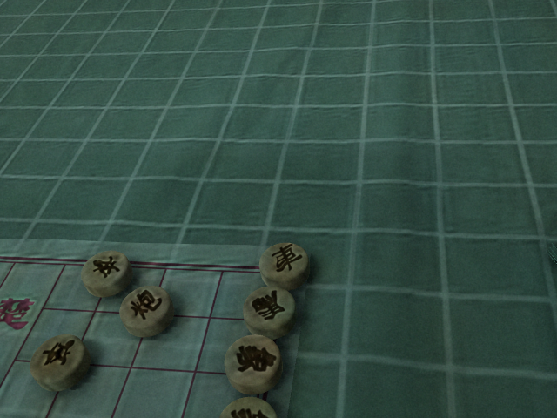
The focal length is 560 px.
the xiangqi soldier at (64, 367) camera distance (mm)	251
closest between point (361, 84) and the xiangqi chariot at (283, 260)	xiangqi chariot at (283, 260)
nearest pick (the xiangqi elephant at (255, 374), point (387, 180))	xiangqi elephant at (255, 374)
